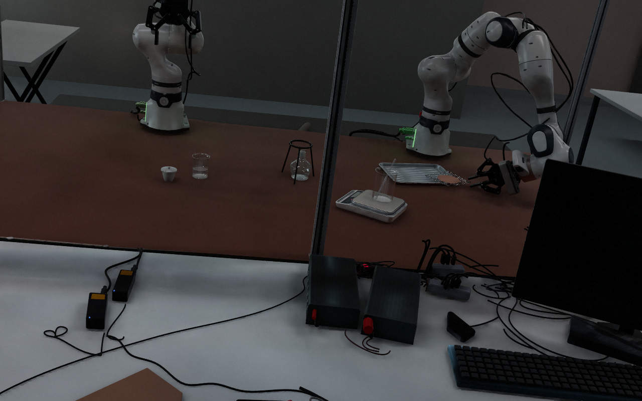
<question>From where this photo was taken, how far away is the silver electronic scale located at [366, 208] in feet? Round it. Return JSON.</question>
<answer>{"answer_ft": 7}</answer>
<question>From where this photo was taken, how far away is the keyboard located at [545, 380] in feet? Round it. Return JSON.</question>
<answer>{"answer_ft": 5}</answer>
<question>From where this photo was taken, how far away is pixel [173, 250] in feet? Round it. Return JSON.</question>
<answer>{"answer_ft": 6}</answer>
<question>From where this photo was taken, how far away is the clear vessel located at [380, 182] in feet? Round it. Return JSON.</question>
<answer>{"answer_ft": 7}</answer>
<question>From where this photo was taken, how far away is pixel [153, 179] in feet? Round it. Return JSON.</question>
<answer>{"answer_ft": 7}</answer>
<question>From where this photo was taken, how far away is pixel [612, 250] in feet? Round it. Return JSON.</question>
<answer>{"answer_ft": 5}</answer>
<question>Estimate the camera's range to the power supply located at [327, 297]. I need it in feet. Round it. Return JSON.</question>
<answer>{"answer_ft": 5}</answer>
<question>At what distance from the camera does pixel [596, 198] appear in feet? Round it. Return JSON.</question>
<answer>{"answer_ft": 5}</answer>
